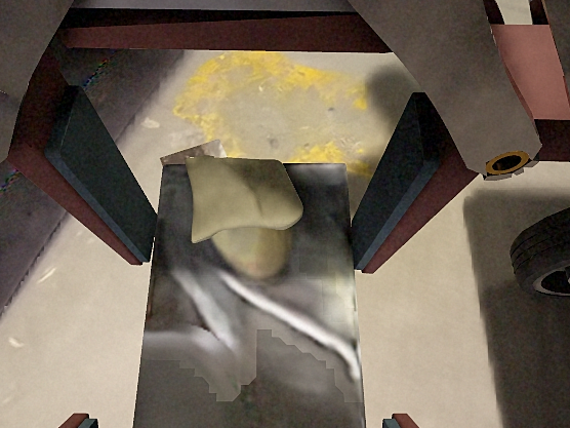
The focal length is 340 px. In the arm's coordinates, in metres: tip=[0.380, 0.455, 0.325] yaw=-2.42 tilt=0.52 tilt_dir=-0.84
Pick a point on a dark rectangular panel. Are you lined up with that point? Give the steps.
Dark rectangular panel: at (272, 348)
Where the gripper would land: (257, 406)
Gap right in the picture: about 0.009 m
Gap up in the picture: about 0.023 m
Picture right, in the arm's axes = (cos(yaw), sin(yaw)) = (cos(-2.42), sin(-2.42)) = (-0.751, -0.661)
Picture up, in the arm's axes = (-sin(yaw), cos(yaw)) = (0.661, -0.751)
Move = gap right * picture right + gap up * picture up = 0.009 * (-0.751, -0.661) + 0.023 * (0.661, -0.751) = (0.008, -0.023) m
Goal = tip + move = (0.380, 0.455) + (0.008, -0.023) = (0.388, 0.432) m
Length of the move = sqrt(0.008^2 + (-0.023)^2) = 0.024 m
Lined up (within 0.02 m)? 0.024 >= 0.02, so no
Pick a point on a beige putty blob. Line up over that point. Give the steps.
Beige putty blob: at (216, 192)
Where the gripper would land: (257, 406)
Gap right in the picture: about -0.011 m
Gap up in the picture: about 0.076 m
Picture right, in the arm's axes = (cos(yaw), sin(yaw)) = (cos(-2.42), sin(-2.42)) = (-0.751, -0.661)
Picture up, in the arm's axes = (-sin(yaw), cos(yaw)) = (0.661, -0.751)
Move = gap right * picture right + gap up * picture up = -0.011 * (-0.751, -0.661) + 0.076 * (0.661, -0.751) = (0.058, -0.050) m
Goal = tip + move = (0.380, 0.455) + (0.058, -0.050) = (0.438, 0.405) m
Length of the move = sqrt(0.058^2 + (-0.050)^2) = 0.077 m
Lined up before moving (within 0.02 m)? 0.077 >= 0.02, so no
